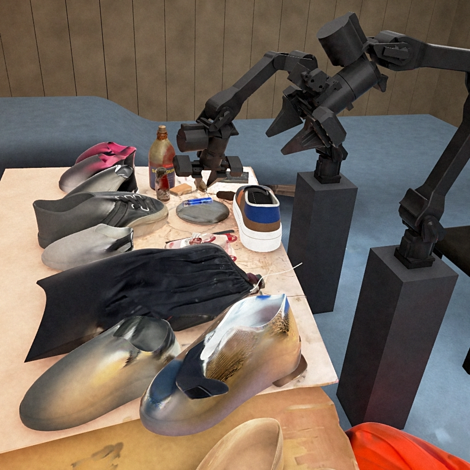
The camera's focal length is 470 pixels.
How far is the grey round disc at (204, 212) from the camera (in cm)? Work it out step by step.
Real size ≈ 13.5 cm
Edge pixels: (177, 215), (229, 210)
Size in the image = √((229 - 177)² + (215 - 210)²) = 52 px
Depth = focal length · real size / size in the image = 470 · 13.5 / 52 = 122.0 cm
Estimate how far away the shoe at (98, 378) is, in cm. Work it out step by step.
Real size ≈ 10.4 cm
Edge pixels: (79, 346), (117, 408)
Size in the image = √((117 - 79)² + (408 - 346)²) = 73 px
Depth = focal length · real size / size in the image = 470 · 10.4 / 73 = 67.0 cm
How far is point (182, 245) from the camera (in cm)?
98.8
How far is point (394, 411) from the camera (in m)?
1.23
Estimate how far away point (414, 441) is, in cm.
102.2
